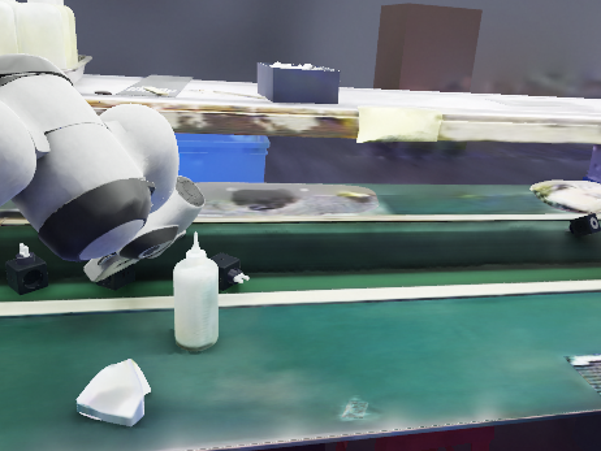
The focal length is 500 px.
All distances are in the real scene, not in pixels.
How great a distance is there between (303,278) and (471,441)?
554 mm

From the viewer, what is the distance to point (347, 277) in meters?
1.19

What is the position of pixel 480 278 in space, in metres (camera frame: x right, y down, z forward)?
(0.443, 0.130, 1.216)

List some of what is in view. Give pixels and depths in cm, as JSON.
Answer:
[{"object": "squeeze bottle", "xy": [39, 37], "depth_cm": 90.4}]

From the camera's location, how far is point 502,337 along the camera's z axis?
38.98 inches

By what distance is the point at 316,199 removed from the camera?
1.68 metres

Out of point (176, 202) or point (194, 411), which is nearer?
point (194, 411)

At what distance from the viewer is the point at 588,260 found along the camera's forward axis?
1.35 meters

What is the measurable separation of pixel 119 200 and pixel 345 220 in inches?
43.02

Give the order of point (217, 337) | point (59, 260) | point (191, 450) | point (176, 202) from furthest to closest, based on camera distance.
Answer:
1. point (59, 260)
2. point (217, 337)
3. point (176, 202)
4. point (191, 450)

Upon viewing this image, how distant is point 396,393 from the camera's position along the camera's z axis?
829 mm

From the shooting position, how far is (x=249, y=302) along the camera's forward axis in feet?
3.47

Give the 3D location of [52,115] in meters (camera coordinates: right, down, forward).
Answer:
(-0.226, -0.102, 0.465)

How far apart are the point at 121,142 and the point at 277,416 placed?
467 millimetres

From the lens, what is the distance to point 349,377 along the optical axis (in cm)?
86.0

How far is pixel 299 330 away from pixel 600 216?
1276 mm

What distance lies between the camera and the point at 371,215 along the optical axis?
1.60 meters

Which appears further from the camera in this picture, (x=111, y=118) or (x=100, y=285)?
(x=100, y=285)
